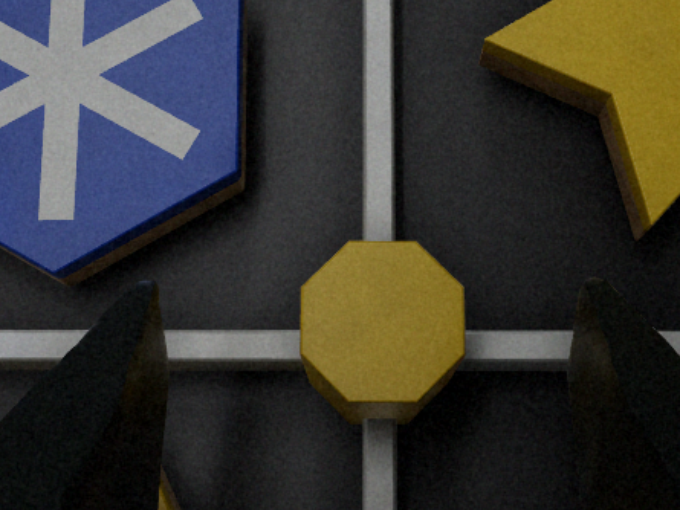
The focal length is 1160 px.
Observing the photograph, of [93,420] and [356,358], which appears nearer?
[93,420]

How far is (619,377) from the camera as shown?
7.4 cm

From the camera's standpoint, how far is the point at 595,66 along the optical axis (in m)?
0.108

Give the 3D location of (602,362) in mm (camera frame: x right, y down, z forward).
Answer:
(18, 7, 78)

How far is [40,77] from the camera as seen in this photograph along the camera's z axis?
0.109m

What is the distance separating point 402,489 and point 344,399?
0.070 ft

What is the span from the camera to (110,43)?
0.109m

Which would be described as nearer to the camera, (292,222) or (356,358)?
(356,358)

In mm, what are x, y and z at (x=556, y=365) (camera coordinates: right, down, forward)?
(20, 10, 106)

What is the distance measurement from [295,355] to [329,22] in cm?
3.6

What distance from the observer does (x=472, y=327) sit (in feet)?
0.365

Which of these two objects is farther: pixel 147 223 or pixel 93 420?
pixel 147 223

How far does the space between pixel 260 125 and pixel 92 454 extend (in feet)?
0.178

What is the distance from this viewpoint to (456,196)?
4.49 inches

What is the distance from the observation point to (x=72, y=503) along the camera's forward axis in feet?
0.215

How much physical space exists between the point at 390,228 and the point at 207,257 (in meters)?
0.019

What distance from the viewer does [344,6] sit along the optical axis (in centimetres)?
11.9

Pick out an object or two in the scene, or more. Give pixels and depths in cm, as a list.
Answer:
- snowflake cookie [46, 57]: 10.9 cm
